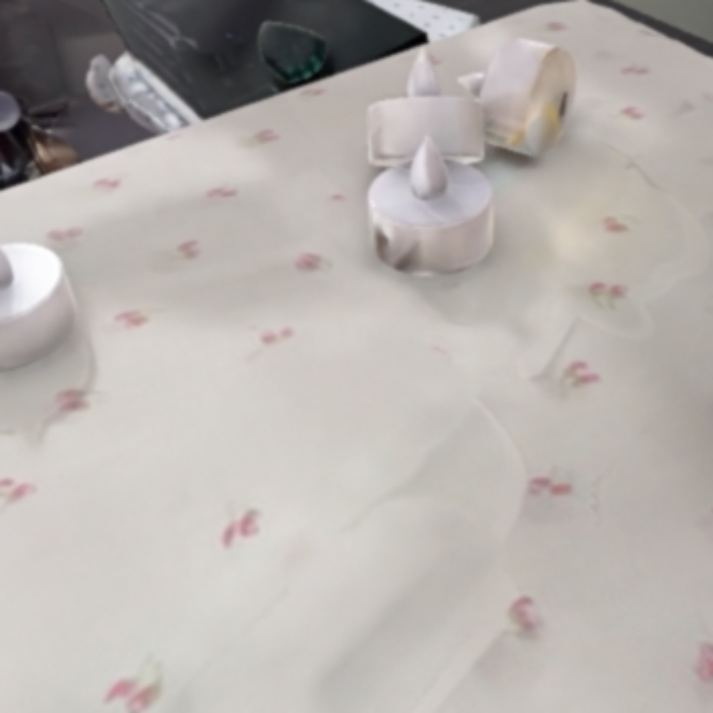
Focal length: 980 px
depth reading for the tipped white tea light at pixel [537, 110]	31.0 cm
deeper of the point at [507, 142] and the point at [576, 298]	The point at [507, 142]
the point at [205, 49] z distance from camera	114.9 cm
